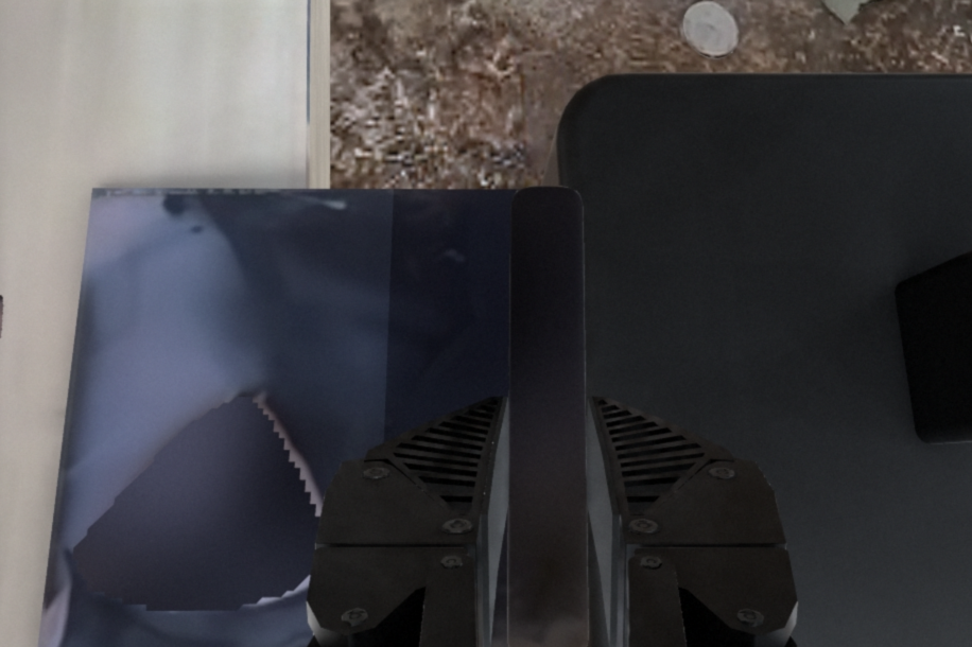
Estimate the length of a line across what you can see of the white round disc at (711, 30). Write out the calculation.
Actual size ≈ 9.0 cm
Opposite edges: (688, 7), (733, 51)
Size in the image = √((733 − 688)² + (51 − 7)²) = 63 px
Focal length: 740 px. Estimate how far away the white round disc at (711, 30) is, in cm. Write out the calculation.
Depth = focal length × actual size ÷ size in the image = 740 × 9.0 ÷ 63 = 105.7 cm
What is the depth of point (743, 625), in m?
0.089
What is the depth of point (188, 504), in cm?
18.6
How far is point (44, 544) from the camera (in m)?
0.185
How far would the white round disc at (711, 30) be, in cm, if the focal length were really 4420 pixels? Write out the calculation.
Depth = focal length × actual size ÷ size in the image = 4420 × 9.0 ÷ 63 = 631.4 cm
